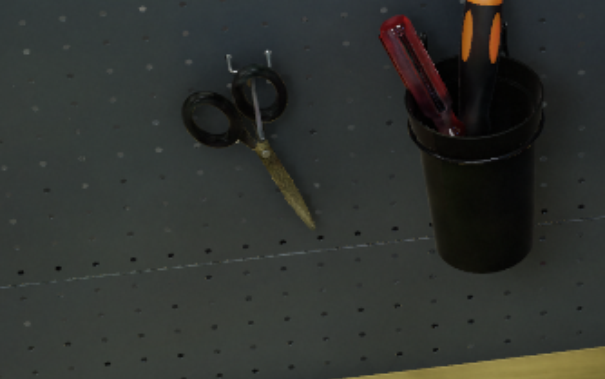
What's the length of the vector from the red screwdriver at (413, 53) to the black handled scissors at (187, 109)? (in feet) Approximately 0.5 feet.
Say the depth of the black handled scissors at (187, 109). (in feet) Approximately 7.5 feet.
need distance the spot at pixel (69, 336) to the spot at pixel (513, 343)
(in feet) Approximately 1.0 feet.
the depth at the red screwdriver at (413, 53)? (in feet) Approximately 7.4 feet.
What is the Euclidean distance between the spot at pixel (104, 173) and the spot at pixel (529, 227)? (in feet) Approximately 0.9 feet.
